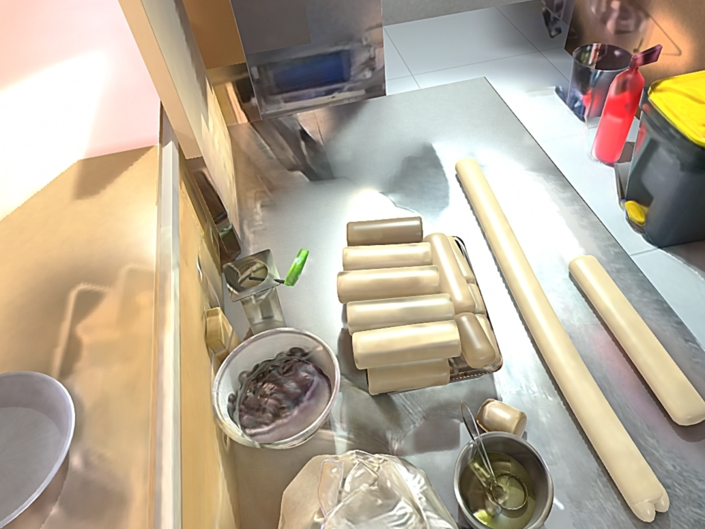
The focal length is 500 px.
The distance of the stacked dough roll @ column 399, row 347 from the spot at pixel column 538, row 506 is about 0.281 metres.
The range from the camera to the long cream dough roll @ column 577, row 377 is 0.768 metres.
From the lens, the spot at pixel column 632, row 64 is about 2.029 metres away.
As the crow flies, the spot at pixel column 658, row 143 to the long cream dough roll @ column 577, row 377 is 1.428 metres.
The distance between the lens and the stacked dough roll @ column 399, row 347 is 0.731 metres.
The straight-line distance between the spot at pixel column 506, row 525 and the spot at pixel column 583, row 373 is 0.267 metres.
